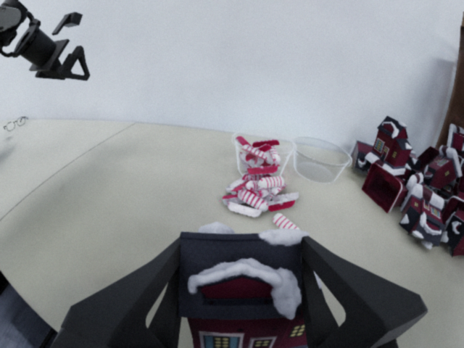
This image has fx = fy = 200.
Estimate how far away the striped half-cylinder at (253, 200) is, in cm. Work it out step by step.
Real size ≈ 5.1 cm
Opposite edges: (239, 192), (267, 208)
Apparent size = √((267 - 239)² + (208 - 192)²) = 32 px
Distance = focal length · real size / apparent size = 200 · 5.1 / 32 = 31.9 cm
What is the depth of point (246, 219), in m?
0.300
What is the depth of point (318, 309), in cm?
7.7
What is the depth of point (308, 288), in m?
0.085
